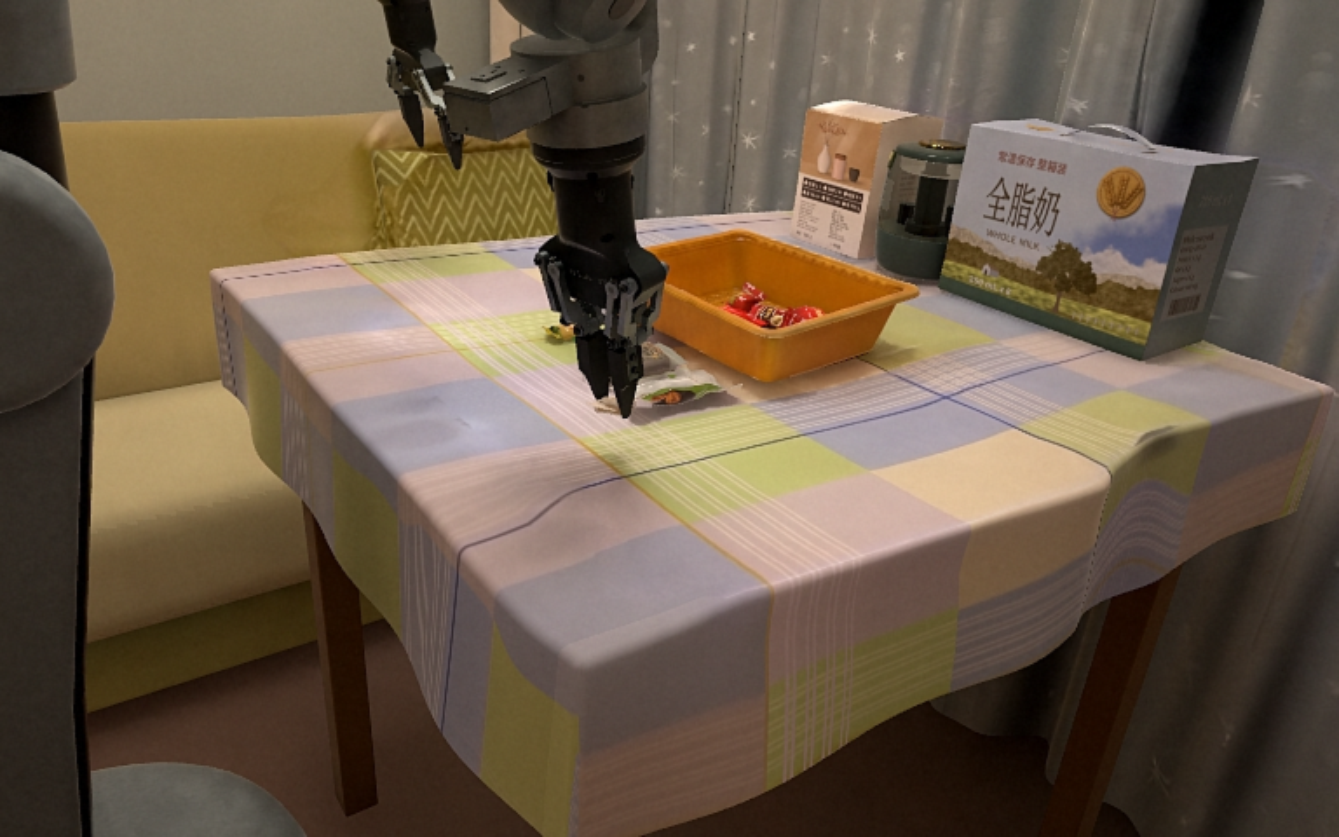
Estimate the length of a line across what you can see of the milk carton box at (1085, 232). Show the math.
Actual span ≈ 28.1 cm
Edge pixels: (955, 203), (1225, 265)
Apparent span = √((1225 − 955)² + (265 − 203)²) = 277 px
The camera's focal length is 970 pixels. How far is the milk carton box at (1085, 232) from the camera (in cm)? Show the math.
Distance from the camera = focal length × actual span ÷ apparent span = 970 × 28.1 ÷ 277 = 98.4 cm
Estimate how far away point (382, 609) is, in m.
0.741
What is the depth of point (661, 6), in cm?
181.5
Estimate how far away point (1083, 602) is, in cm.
78.4
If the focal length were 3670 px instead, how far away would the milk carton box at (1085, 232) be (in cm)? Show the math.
Distance from the camera = focal length × actual span ÷ apparent span = 3670 × 28.1 ÷ 277 = 372.3 cm
